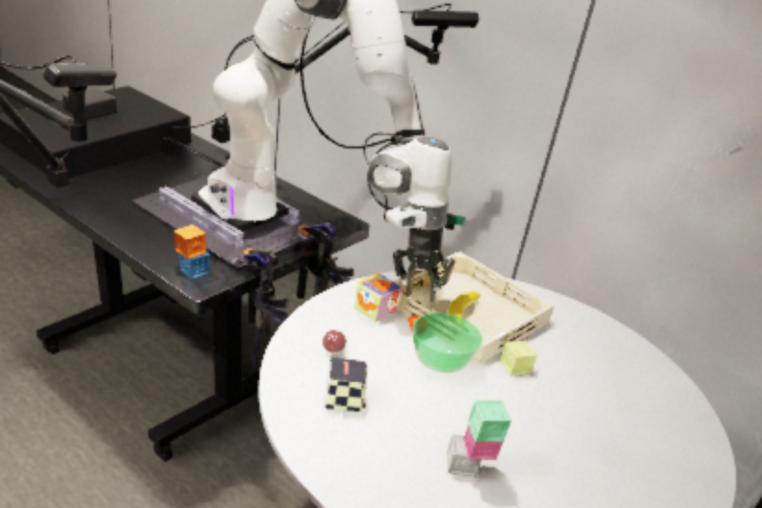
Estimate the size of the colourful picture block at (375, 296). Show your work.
Physical size: about 11.3 cm
Opposite edges: (357, 285), (397, 309)
Apparent size = sqrt((397 - 357)^2 + (309 - 285)^2) = 47 px
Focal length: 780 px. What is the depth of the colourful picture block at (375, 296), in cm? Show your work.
Distance from the camera = focal length * physical size / apparent size = 780 * 11.3 / 47 = 187.5 cm
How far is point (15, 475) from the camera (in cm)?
228.2
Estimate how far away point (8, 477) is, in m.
2.273
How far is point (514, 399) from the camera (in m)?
1.661
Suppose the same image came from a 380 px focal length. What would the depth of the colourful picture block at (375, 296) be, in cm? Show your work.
Distance from the camera = focal length * physical size / apparent size = 380 * 11.3 / 47 = 91.4 cm
